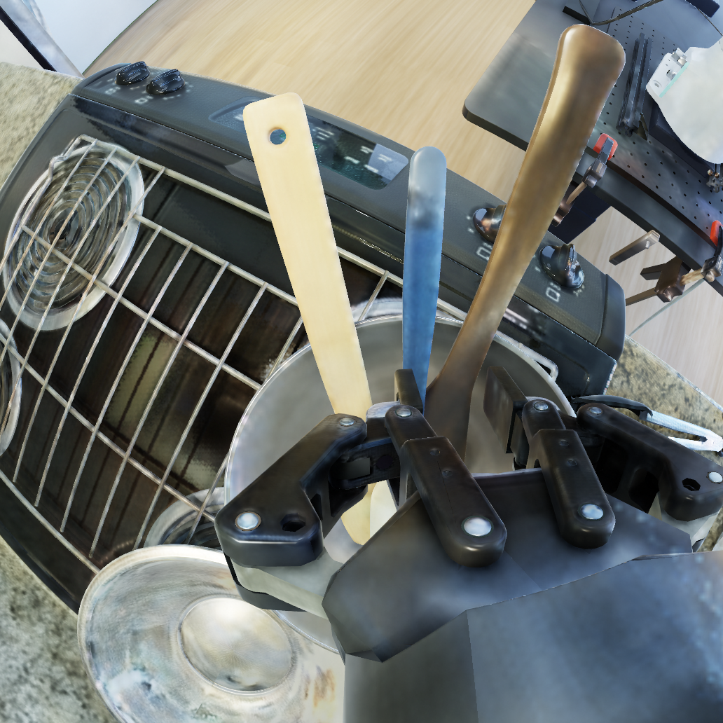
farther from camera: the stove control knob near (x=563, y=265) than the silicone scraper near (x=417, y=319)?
yep

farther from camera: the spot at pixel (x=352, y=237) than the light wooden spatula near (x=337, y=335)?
yep

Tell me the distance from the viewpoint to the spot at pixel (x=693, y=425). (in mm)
about 316 millimetres

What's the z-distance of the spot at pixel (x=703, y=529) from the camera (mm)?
about 75 millimetres

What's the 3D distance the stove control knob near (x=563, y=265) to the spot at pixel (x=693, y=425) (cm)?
about 22.6 centimetres

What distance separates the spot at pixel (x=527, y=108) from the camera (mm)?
about 425 millimetres

